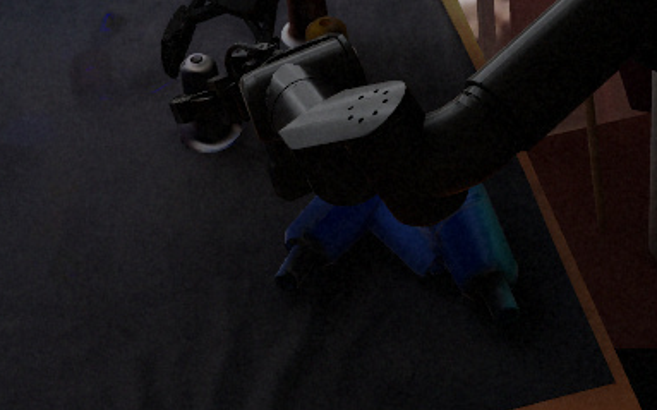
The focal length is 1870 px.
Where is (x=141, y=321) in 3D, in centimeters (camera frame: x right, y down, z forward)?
(-21.5, 13.4, 215.0)

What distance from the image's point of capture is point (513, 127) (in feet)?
5.464

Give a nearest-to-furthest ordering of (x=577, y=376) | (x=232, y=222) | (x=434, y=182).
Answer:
(x=434, y=182) < (x=577, y=376) < (x=232, y=222)

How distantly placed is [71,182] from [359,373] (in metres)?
0.492

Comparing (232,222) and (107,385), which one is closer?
(107,385)

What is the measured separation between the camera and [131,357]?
2112mm

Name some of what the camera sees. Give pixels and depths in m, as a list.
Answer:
- large blue-teal cylinder [481, 258]: 2.085 m

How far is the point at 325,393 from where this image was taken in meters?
2.048

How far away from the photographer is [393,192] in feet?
5.558

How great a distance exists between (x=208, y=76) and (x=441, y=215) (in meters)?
0.649

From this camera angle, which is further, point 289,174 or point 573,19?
point 289,174

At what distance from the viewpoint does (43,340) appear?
2144mm

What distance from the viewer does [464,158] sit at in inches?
65.30

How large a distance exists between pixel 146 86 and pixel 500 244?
1.922ft

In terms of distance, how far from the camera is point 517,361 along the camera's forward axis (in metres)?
2.054

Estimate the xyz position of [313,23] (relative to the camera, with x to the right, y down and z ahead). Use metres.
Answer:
(-0.019, -0.230, 2.367)

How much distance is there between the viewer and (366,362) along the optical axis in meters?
2.073

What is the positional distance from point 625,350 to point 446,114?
4.250 feet
